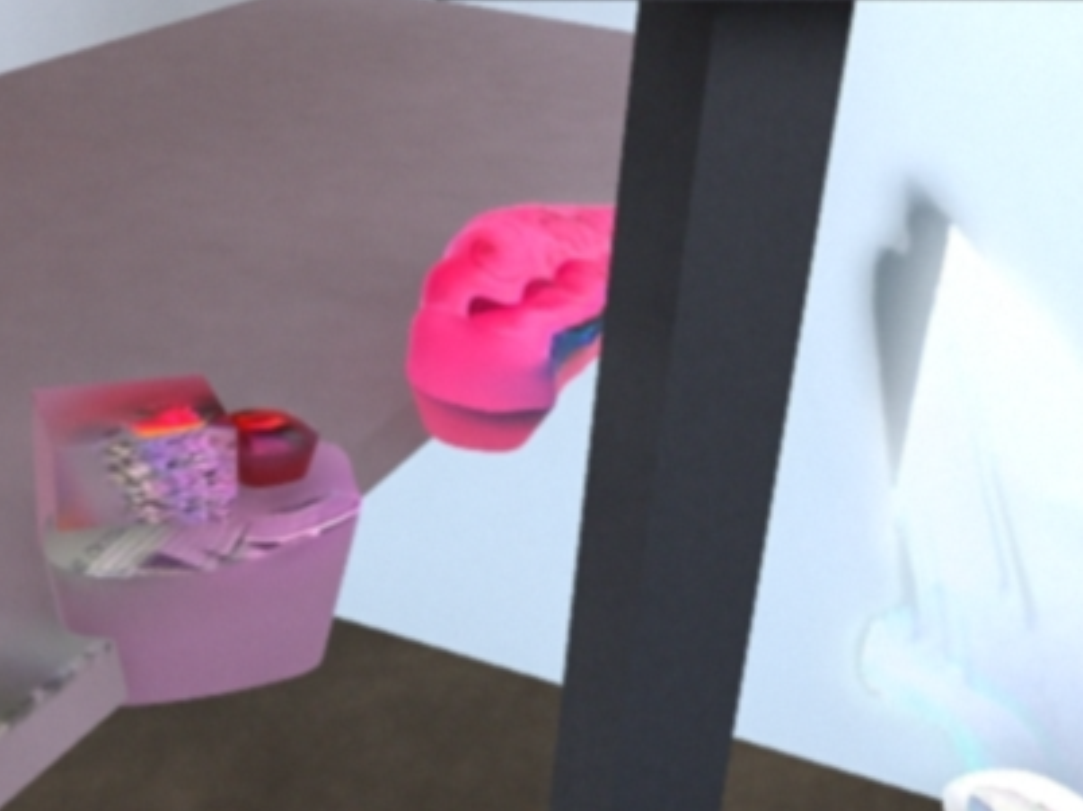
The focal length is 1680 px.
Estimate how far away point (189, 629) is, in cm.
47.0
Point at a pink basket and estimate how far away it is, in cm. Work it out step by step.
Position in the image: (179, 596)
Edge pixels: (186, 374), (214, 695)
Apparent size = √((214 - 186)² + (695 - 374)²) = 322 px
Actual size ≈ 9.3 cm
Depth = focal length · actual size / apparent size = 1680 · 9.3 / 322 = 48.5 cm
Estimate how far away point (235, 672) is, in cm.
48.5
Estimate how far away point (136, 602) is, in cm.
45.5
